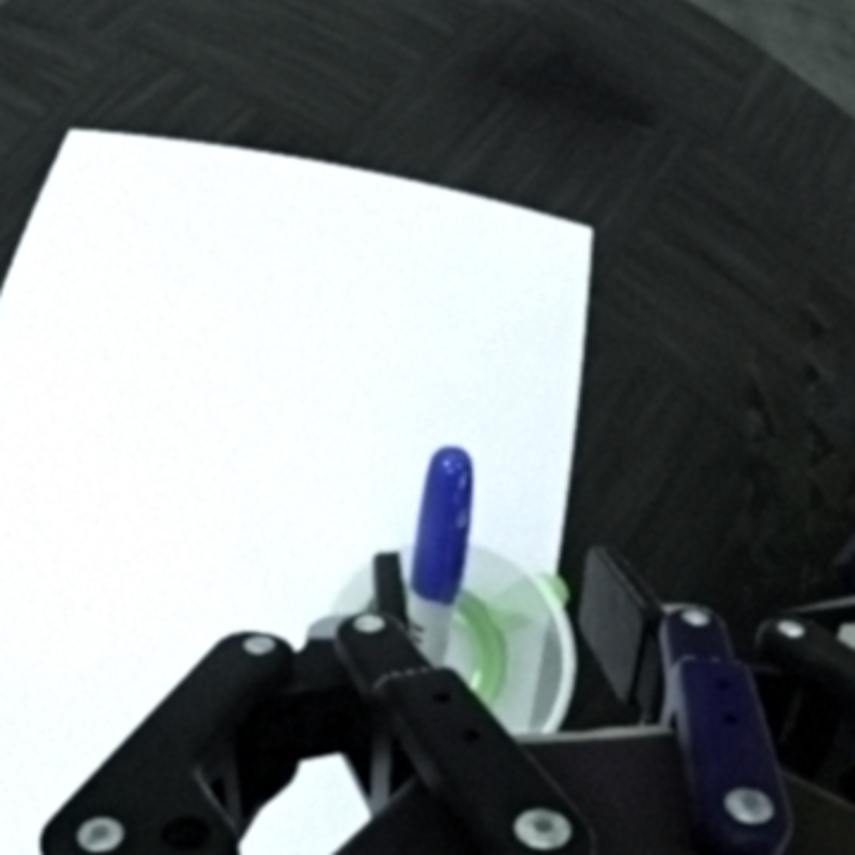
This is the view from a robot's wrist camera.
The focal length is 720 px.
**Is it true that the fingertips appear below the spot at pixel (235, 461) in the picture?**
Yes.

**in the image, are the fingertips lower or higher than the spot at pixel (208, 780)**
The fingertips are higher in the image.

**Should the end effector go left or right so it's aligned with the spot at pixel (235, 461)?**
Pretty sure it's left.

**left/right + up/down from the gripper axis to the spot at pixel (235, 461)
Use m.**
It's 0.087 meters left and 0.012 meters down in the gripper's frame.

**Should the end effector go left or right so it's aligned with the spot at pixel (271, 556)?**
Pretty sure it's left.

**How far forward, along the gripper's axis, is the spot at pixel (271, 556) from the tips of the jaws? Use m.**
0.134 meters more.

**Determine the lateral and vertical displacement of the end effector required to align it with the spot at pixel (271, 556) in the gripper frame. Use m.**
To center the spot at pixel (271, 556) on the tool axis, the gripper moves 0.070 meters left and 0.049 meters down.

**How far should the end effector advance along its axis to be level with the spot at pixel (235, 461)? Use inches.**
Approx. 6.1 inches.

